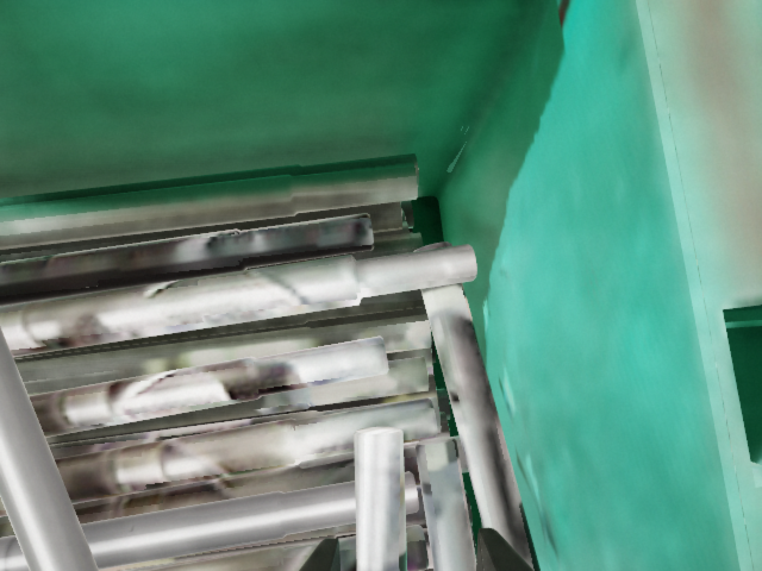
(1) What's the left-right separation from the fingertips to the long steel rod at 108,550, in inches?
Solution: 3 inches to the left
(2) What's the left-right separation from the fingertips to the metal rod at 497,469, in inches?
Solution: 1 inch to the right
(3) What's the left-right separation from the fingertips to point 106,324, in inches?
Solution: 3 inches to the left
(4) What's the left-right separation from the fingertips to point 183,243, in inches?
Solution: 2 inches to the left
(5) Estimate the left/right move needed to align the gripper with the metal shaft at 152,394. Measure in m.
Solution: 0.06 metres to the left
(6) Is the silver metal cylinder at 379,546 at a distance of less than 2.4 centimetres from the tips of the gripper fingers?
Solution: Yes
